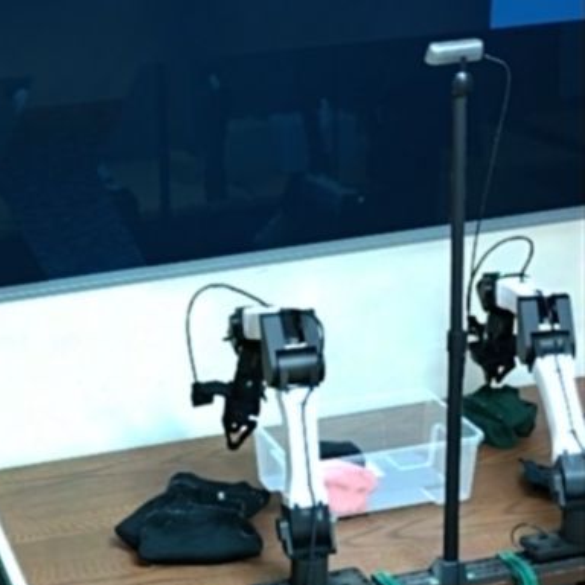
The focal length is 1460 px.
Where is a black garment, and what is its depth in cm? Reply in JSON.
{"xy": [159, 535], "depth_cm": 263.8}
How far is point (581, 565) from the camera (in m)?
2.526
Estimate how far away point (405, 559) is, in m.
2.593
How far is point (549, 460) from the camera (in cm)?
294.0
